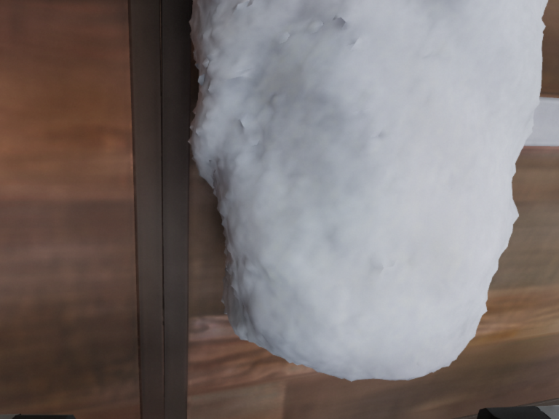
### Which one is closer up, the surface at 394,164 or the surface at 118,373? Answer in JSON.
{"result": "surface at 394,164"}

### Estimate the distance that separates the surface at 488,211 and the surface at 394,164. Give it in millimeters. Answer in JSON.
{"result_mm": 31}

### Depth reading at the surface at 57,268 (millimeters)? Answer in JSON.
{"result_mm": 181}

